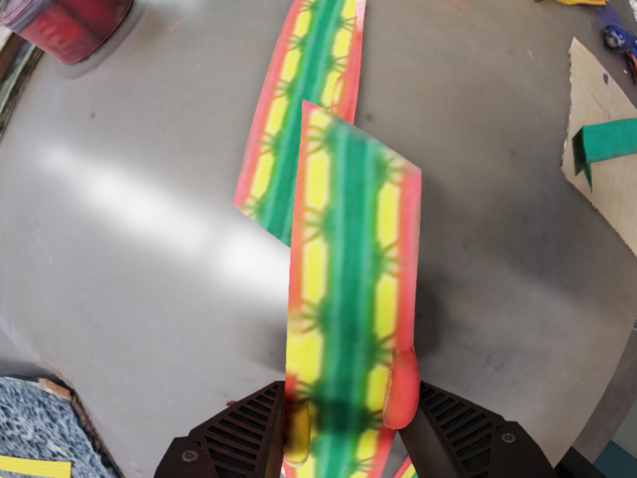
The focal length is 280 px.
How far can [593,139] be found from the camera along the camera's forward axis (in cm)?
13.6

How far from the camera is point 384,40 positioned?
14.0 centimetres

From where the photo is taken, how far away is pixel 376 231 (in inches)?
3.88

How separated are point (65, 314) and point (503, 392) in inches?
12.69

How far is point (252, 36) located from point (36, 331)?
28.8cm

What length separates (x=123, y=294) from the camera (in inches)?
5.71

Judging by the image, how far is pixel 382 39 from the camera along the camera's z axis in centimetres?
14.0

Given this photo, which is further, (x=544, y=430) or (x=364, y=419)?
(x=544, y=430)

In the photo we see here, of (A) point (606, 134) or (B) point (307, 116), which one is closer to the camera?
(B) point (307, 116)

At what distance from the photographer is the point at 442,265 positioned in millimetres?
144

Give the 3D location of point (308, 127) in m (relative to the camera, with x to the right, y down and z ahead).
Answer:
(-0.004, -0.043, 0.103)

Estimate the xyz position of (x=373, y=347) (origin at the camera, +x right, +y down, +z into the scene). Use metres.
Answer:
(0.020, 0.039, 0.095)

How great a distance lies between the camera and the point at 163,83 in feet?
0.461

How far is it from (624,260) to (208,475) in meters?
0.316

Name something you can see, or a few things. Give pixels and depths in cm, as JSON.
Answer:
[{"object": "green strip", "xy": [603, 134], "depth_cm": 13.6}]

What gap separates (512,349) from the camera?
0.479 ft

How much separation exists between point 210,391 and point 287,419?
8.3 cm

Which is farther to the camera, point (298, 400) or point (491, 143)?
point (491, 143)
